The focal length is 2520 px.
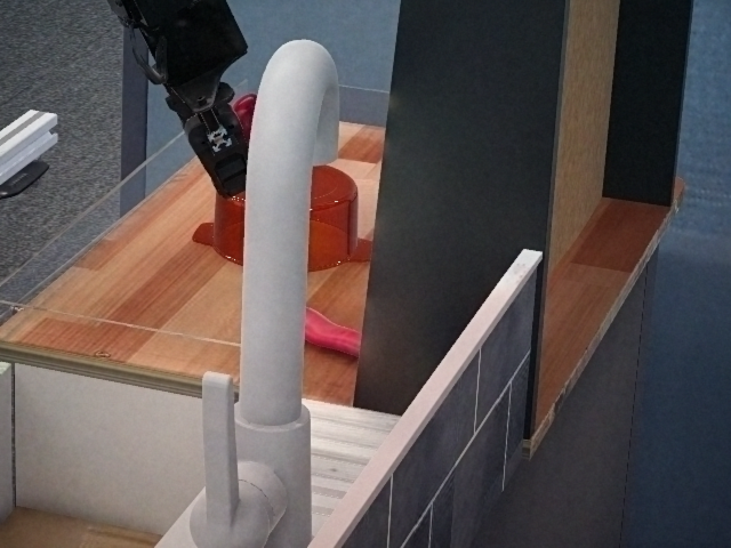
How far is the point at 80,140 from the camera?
304.9 centimetres

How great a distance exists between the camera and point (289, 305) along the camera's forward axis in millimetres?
1038

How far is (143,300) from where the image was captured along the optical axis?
134.6cm

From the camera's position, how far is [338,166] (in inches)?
60.83

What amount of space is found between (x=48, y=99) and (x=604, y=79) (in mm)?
1803

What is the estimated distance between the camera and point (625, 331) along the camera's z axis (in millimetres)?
1486

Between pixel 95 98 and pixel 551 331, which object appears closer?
pixel 551 331

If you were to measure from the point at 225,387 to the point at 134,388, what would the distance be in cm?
29.3

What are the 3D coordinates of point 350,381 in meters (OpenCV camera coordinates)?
(-0.008, 0.054, 1.268)

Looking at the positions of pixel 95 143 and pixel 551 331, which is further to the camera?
pixel 95 143

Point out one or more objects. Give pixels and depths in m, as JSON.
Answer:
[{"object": "tap spout", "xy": [273, 220], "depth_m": 1.021}, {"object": "tap lever", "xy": [246, 508], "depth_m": 1.030}]

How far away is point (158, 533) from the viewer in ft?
4.286

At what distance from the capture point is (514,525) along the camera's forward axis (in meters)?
1.266

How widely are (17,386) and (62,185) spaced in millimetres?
1629

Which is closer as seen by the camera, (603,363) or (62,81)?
(603,363)

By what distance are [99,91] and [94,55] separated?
14.5 centimetres

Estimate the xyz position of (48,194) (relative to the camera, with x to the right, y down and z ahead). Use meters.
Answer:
(-0.362, -0.091, 2.885)

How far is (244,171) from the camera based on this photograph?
136.2 centimetres
